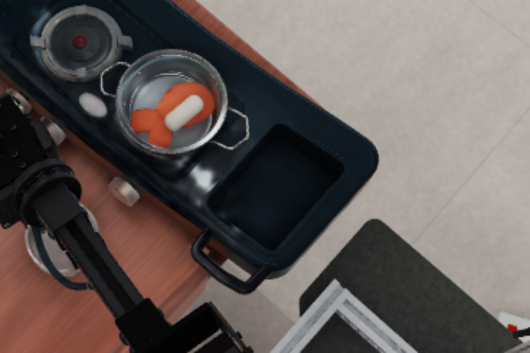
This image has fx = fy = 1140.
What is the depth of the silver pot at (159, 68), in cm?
102.5
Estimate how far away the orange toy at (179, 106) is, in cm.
103.2
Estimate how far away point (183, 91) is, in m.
1.029
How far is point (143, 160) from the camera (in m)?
1.026
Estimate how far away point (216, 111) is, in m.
1.029
